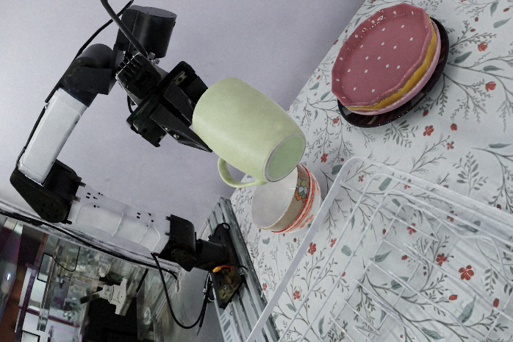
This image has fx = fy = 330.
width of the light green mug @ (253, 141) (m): 0.120
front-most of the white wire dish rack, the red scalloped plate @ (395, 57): white wire dish rack
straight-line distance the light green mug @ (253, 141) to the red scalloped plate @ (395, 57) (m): 0.282
